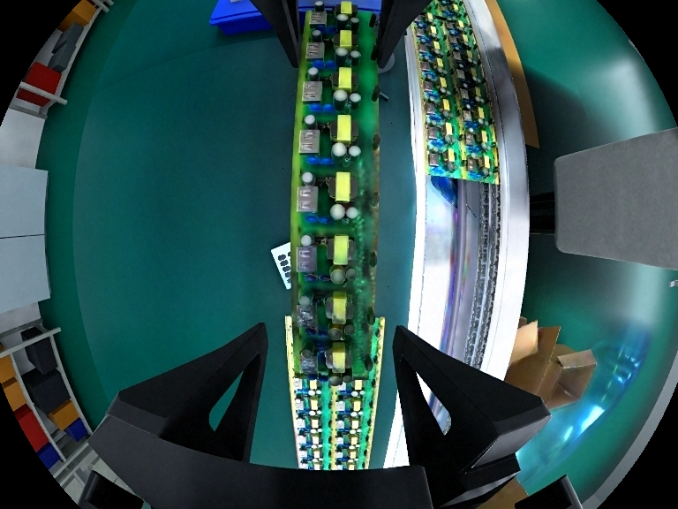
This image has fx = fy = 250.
How do I reposition the tool tip sideways and up or down so it's aimed at the green circuit board panel located at x=442, y=89? No need to be exact.
right 12 cm, up 16 cm
How do I reposition the tool tip sideways and up or down so it's aimed at the conveyor rail located at x=498, y=350? No need to be exact.
right 21 cm, down 14 cm
How do I reposition the tool tip sideways and up or down so it's aimed at the green circuit board strip located at x=332, y=249? No need to be exact.
right 0 cm, up 3 cm
